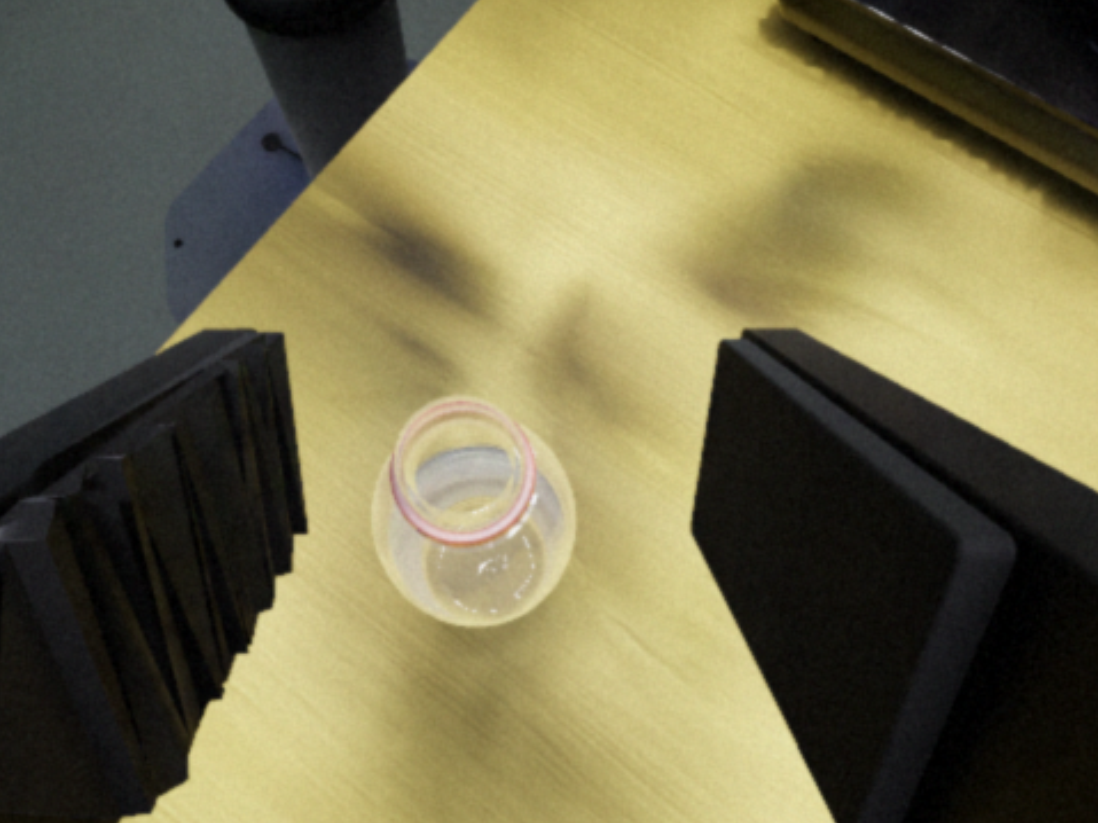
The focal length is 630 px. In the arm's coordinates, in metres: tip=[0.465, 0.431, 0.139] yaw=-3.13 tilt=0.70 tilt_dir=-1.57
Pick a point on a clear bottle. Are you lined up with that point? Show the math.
Clear bottle: at (468, 489)
Where the gripper would land if lowered straight down: (498, 500)
Error right in the image ~ -0.015 m
Error up in the image ~ 0.038 m
Image right, in the arm's axes = (cos(yaw), sin(yaw)) = (cos(-3.13), sin(-3.13)) = (-1.000, -0.012)
Image up, in the arm's axes = (-sin(yaw), cos(yaw)) = (0.012, -1.000)
Move = error right * image right + error up * image up = -0.015 * (-1.000, -0.012) + 0.038 * (0.012, -1.000) = (0.015, -0.038) m
Target = tip + move = (0.465, 0.431) + (0.015, -0.038) = (0.480, 0.393) m
Length of the move = sqrt(0.015**2 + (-0.038)**2) = 0.041 m
Lined up (within 0.02 m)? 0.041 >= 0.02, so no
